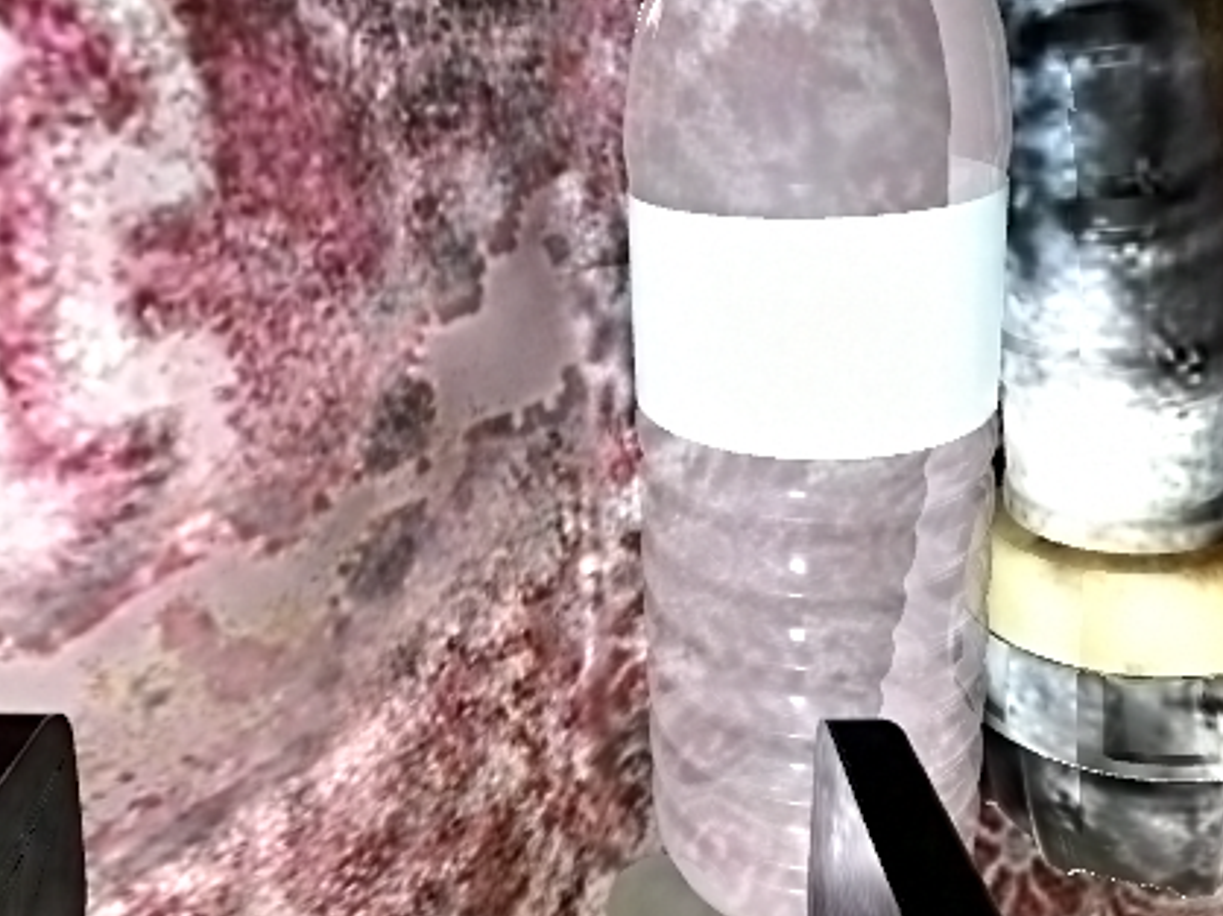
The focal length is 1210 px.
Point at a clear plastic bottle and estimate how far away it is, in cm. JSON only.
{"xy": [832, 139], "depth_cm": 16.8}
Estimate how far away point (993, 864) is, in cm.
26.7
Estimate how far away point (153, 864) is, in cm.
16.9
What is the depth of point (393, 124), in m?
0.17
